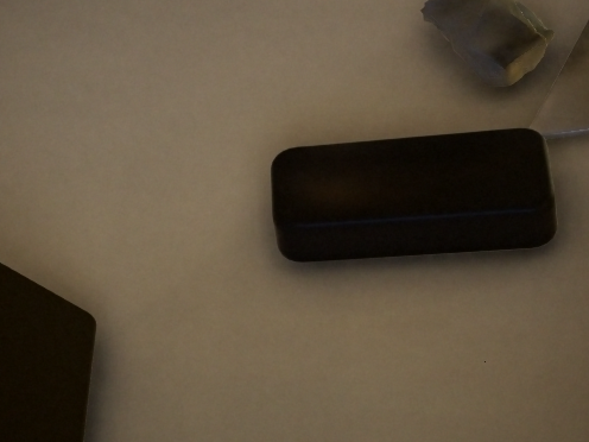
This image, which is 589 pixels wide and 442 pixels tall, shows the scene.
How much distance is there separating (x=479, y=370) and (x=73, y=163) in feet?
0.534

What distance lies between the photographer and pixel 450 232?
811 mm

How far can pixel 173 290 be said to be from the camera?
823mm

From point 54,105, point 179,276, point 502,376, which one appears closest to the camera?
point 502,376

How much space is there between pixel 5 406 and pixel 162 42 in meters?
0.197

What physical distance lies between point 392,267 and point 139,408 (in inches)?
3.41

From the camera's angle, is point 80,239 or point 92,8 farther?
point 92,8

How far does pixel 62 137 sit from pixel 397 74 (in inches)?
4.18

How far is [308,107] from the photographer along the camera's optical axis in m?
0.881

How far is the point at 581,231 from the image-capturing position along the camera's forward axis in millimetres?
820

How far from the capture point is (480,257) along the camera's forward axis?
81.7 cm

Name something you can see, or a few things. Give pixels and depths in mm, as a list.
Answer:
- black rounded bar (502, 200): 809 mm

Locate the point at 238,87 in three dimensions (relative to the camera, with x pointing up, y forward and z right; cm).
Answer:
(4.2, 89.4, -1.8)

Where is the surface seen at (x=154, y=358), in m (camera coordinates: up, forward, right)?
(-0.039, 0.801, -0.039)

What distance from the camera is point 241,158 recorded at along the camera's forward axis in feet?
2.841

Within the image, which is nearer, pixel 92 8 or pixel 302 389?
pixel 302 389

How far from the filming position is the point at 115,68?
91.0cm

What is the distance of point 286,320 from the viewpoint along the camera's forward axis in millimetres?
806
